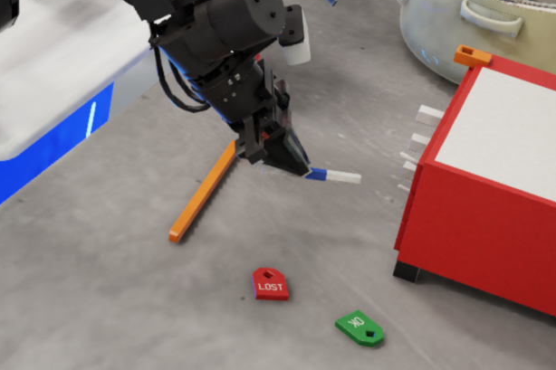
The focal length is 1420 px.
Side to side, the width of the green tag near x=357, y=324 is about 0.04 meters.
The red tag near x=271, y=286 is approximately 0.03 meters in width.
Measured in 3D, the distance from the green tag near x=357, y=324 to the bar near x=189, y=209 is 0.21 meters.
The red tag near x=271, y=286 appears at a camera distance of 1.29 meters.
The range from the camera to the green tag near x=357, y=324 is 1.27 meters.
